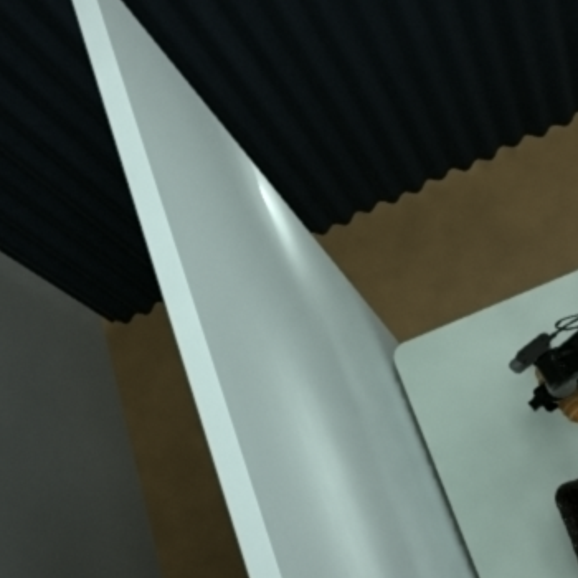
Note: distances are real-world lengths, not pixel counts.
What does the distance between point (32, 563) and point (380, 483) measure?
48.32 inches

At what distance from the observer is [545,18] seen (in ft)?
8.523

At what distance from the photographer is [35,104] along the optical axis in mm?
2405

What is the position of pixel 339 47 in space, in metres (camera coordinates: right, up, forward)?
(0.123, 0.574, 2.478)

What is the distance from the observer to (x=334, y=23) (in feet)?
7.905

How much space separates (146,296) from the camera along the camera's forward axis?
3298 millimetres

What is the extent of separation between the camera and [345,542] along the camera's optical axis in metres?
1.163

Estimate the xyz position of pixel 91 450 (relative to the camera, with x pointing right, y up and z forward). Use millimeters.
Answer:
(-588, -482, 2956)

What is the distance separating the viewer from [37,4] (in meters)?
2.128

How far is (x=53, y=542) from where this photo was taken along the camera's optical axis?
8.314 feet

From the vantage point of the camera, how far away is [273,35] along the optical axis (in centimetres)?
242.1

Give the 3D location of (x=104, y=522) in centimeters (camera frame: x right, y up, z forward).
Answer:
(-53.1, -67.5, 283.4)

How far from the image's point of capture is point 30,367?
2833 mm
